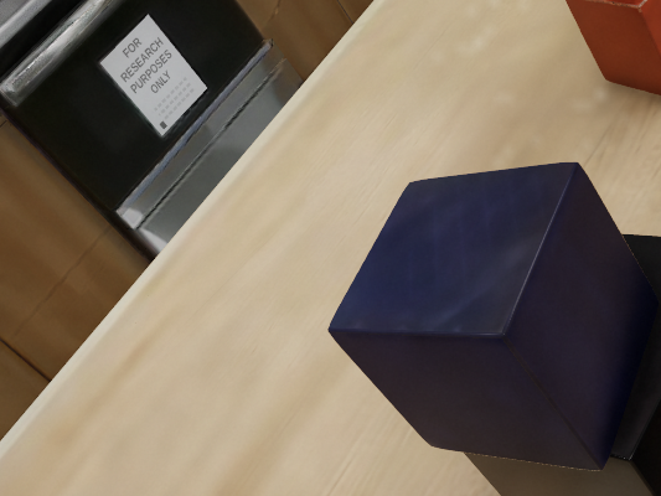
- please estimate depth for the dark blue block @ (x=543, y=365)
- The distance from the camera to the dark blue block @ (x=543, y=365) is 7.3 inches.
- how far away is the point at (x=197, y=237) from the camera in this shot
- The camera depth at the point at (x=197, y=237) is 22.1 inches.
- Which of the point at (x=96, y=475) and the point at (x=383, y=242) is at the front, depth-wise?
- In the comparison between the point at (x=96, y=475) and the point at (x=383, y=242), the closer to the camera is the point at (x=383, y=242).
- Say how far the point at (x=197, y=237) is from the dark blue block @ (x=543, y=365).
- A straight line from the point at (x=197, y=237) to the dark blue block @ (x=543, y=365) would be 15.7 inches long.
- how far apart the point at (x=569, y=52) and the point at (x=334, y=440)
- As the crow flies, the point at (x=569, y=52) to the point at (x=334, y=440) is 9.4 inches.
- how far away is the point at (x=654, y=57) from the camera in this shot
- The z-distance from the camera to the point at (x=654, y=57) is 14.8 inches.
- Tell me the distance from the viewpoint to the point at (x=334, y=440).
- The point at (x=334, y=440) has a depth from the camera of 14.2 inches.
